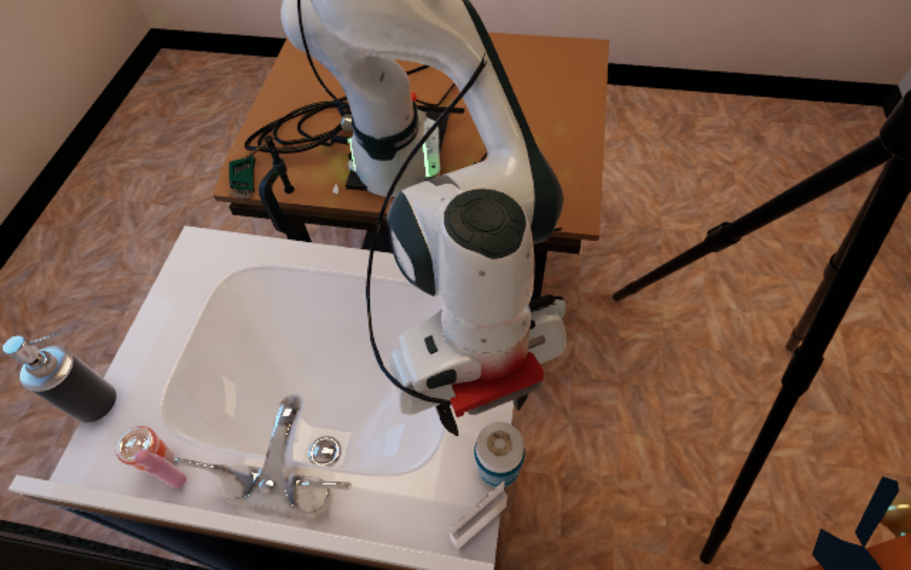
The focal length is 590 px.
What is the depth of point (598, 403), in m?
1.722
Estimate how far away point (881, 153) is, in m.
0.750
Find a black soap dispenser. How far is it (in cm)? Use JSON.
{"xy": [88, 403], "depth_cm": 81.9}
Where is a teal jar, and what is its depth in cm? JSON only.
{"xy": [504, 478], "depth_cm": 74.2}
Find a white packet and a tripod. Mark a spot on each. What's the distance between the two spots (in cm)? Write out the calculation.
White packet: pixel (467, 523), depth ≈ 70.2 cm
Tripod: pixel (883, 208), depth ≈ 76.0 cm
Difference in the image plane ≈ 65.5 cm
Depth difference = 76.0 - 70.2 = 5.8 cm
Straight-line distance = sqrt(difference in the image plane^2 + depth difference^2) = sqrt(65.5^2 + 5.8^2) = 65.8 cm
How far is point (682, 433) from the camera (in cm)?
166.4
